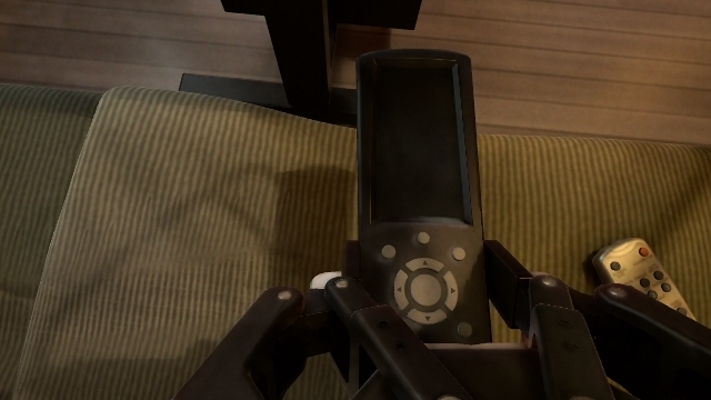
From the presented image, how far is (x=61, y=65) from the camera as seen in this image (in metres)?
0.915

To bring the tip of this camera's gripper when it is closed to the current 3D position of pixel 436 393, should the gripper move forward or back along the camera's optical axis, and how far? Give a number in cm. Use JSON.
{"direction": "back", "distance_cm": 9.9}

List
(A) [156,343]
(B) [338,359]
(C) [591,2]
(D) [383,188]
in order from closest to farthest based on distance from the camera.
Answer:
(B) [338,359]
(D) [383,188]
(A) [156,343]
(C) [591,2]

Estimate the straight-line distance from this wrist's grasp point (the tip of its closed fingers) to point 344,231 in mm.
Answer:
146

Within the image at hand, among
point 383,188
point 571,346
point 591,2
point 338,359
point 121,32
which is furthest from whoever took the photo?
point 591,2

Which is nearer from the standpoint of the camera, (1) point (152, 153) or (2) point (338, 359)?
(2) point (338, 359)

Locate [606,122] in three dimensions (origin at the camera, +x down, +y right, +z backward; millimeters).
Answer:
(-200, 648, -917)

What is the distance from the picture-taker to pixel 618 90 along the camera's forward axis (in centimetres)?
94.7

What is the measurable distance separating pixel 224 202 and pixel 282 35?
1.225 feet

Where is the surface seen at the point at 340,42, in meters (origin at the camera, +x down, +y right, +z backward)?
(-0.427, -0.041, -0.962)

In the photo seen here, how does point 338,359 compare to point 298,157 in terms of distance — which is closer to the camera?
point 338,359

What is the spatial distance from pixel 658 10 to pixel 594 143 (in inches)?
42.11

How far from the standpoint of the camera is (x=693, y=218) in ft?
1.059

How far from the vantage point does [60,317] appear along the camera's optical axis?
28.8cm

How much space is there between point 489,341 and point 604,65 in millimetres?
1120

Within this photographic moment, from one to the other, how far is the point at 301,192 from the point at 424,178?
0.166 meters

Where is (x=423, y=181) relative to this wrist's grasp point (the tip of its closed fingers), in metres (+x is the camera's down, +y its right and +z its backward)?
(-0.034, 0.003, 0.000)

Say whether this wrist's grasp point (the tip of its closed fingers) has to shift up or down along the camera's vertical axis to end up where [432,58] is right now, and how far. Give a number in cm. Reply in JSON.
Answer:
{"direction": "up", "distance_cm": 10.1}

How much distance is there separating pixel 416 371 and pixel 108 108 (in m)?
0.369

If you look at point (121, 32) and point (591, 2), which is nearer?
point (121, 32)

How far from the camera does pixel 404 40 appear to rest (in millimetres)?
971

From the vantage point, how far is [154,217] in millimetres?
302

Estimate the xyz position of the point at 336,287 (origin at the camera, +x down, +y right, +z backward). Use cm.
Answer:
(2.8, -0.6, -11.4)

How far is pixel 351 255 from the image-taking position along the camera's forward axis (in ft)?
0.471

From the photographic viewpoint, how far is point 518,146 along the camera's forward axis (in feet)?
1.094

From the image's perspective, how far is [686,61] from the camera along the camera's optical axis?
38.61 inches

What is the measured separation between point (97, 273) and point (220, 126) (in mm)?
160
